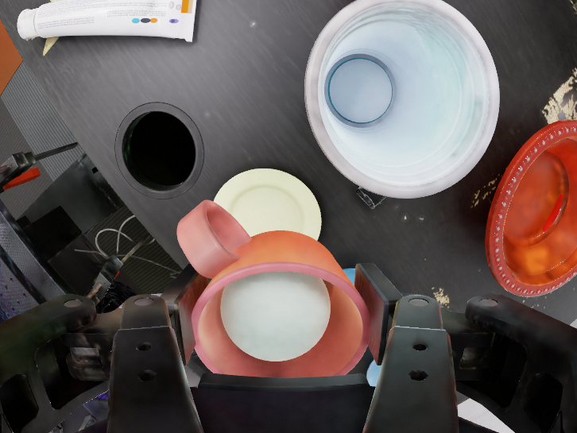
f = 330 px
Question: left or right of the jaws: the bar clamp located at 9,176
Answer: Left!

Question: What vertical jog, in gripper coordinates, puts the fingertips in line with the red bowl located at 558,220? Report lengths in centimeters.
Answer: The gripper should go 1.2cm down.

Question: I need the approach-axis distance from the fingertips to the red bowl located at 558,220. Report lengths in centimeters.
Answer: About 15.1cm along the axis.

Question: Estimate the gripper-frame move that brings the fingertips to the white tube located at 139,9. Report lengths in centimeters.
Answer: You'd move 11.4cm left, 17.4cm up and 11.4cm forward.

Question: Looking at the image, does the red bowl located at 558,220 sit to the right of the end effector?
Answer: Yes

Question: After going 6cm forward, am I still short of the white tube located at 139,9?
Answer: Yes

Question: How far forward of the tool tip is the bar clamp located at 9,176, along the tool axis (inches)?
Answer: About 8.1in along the axis.

